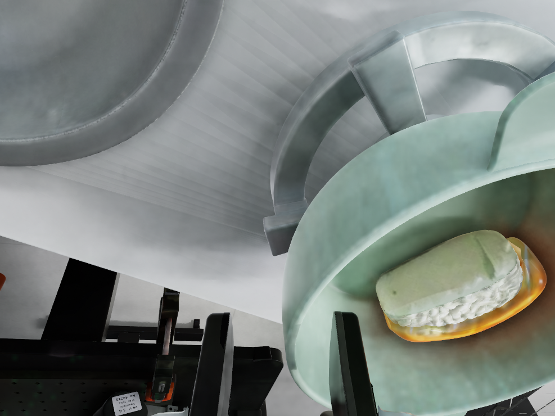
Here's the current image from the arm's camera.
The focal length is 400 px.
Operator: In the actual world, the spot at [311, 229] is how far from the toy food at [446, 288]?
Robot: 0.069 m
Operator: In the actual world, the spot at [169, 157] is how far from the spot at [216, 403]?
Robot: 0.099 m
Operator: In the actual world, the spot at [89, 402] is how far from the spot at [341, 370]?
Robot: 0.553 m
Operator: In the actual world, the spot at [150, 235] is how far from the spot at [163, 161]?
Robot: 0.042 m
Operator: Range to the toy food at [446, 288]?
Robot: 0.146 m
